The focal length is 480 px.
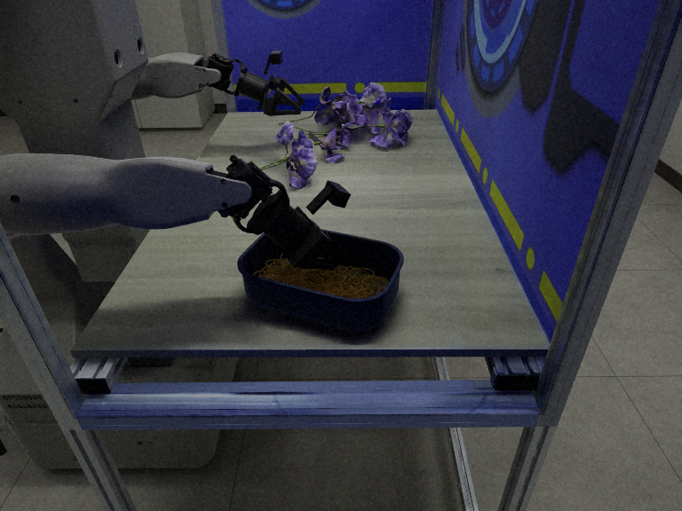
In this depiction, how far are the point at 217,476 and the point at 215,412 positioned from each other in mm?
790

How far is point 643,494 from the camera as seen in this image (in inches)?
49.78

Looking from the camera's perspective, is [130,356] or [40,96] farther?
[40,96]

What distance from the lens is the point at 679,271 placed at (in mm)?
2084

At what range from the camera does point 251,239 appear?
3.096 feet

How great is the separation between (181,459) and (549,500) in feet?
3.164

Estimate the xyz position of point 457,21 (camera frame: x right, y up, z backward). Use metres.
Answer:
(0.316, 0.633, -1.306)

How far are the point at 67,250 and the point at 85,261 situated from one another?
4.498 feet

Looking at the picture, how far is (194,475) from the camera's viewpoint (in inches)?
52.30

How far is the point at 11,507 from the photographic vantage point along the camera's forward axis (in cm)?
125.9

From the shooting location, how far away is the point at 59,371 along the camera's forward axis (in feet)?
2.044

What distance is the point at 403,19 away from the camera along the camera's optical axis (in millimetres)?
1518

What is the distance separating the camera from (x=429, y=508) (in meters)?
1.241

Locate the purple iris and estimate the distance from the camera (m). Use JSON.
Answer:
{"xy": [304, 161], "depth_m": 1.116}

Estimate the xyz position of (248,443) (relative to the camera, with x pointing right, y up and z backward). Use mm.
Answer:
(-271, -548, -1409)

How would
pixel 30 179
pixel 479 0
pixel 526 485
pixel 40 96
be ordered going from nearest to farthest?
pixel 30 179
pixel 526 485
pixel 40 96
pixel 479 0

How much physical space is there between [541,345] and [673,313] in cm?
153.2

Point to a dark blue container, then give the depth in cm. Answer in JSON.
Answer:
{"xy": [344, 314], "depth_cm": 69.5}

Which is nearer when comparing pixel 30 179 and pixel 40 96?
pixel 30 179
